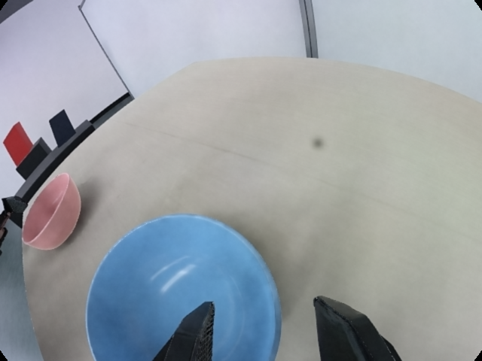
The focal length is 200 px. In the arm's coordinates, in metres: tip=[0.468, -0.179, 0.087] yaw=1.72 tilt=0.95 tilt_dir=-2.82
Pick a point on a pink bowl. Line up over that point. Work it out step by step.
Pink bowl: pixel (58, 223)
Going straight down, the gripper lands at: (269, 311)
Offset right in the image ≈ -0.257 m
Offset up in the image ≈ 0.070 m
Image right, in the arm's axes = (cos(yaw), sin(yaw)) = (cos(1.72), sin(1.72)) = (-0.149, 0.989)
Image up, in the arm's axes = (-sin(yaw), cos(yaw)) = (-0.989, -0.149)
Move = offset right · image right + offset up · image up = -0.257 · (-0.149, 0.989) + 0.070 · (-0.989, -0.149) = (-0.031, -0.265) m
Goal = tip + move = (0.468, -0.179) + (-0.031, -0.265) = (0.437, -0.444) m
Distance to move = √((-0.031)² + (-0.265)²) = 0.267 m
Already lined up (within 0.02 m)? 0.267 ≥ 0.02, so no
